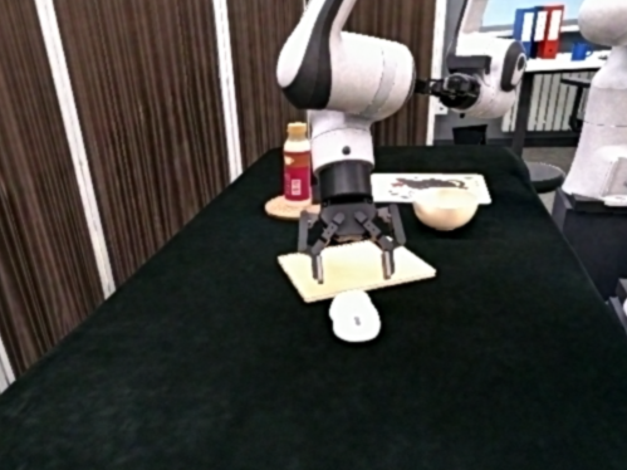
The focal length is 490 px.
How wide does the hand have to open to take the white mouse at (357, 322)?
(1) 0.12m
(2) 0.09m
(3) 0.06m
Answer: (3)
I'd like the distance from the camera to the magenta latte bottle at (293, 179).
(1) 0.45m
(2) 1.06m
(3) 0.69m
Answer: (2)
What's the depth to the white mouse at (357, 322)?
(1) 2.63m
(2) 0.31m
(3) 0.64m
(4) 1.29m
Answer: (3)
